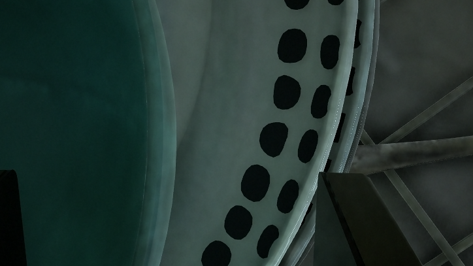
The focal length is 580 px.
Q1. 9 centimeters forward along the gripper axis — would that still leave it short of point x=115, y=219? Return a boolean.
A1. False

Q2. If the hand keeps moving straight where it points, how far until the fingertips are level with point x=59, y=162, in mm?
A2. 75

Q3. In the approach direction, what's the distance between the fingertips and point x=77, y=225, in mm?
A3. 64

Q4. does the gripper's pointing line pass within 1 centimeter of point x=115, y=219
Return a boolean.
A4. False

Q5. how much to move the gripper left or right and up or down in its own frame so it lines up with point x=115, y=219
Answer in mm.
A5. left: 19, down: 24

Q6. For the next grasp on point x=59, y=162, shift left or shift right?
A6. left

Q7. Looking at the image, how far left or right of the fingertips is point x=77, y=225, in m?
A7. left: 0.031

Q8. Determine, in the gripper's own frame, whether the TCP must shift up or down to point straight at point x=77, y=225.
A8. down

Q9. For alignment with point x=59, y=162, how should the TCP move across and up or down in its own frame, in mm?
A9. left: 37, down: 16

